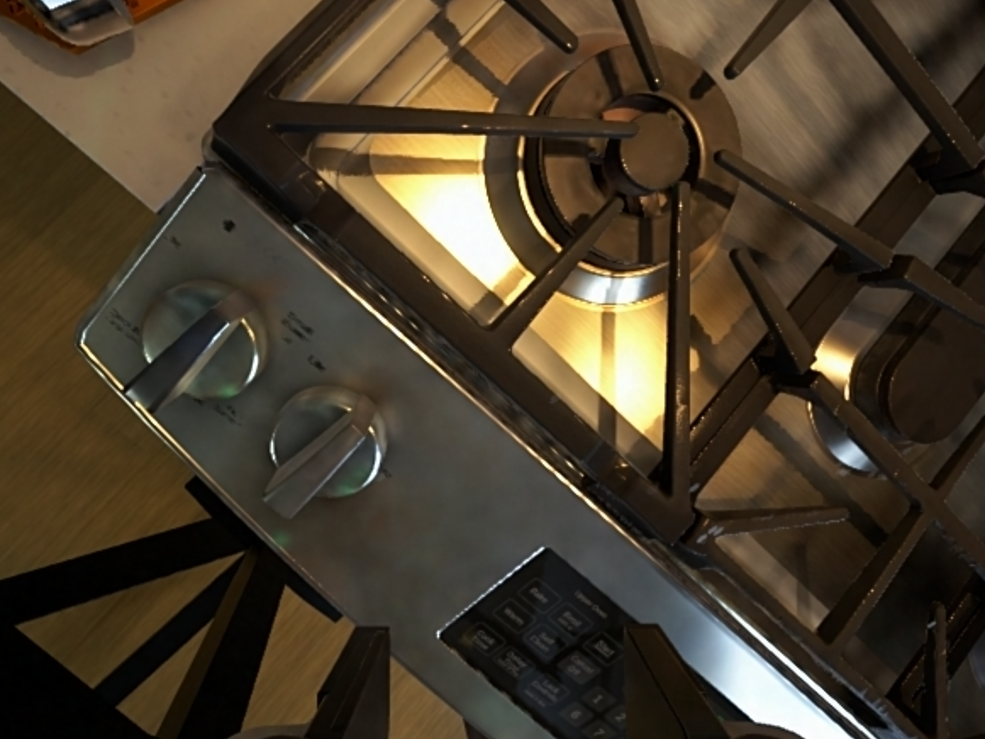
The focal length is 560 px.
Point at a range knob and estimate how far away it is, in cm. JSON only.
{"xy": [345, 434], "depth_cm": 22.4}
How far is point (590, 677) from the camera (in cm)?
30.6
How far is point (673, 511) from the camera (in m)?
0.267
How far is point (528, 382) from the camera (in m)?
0.249
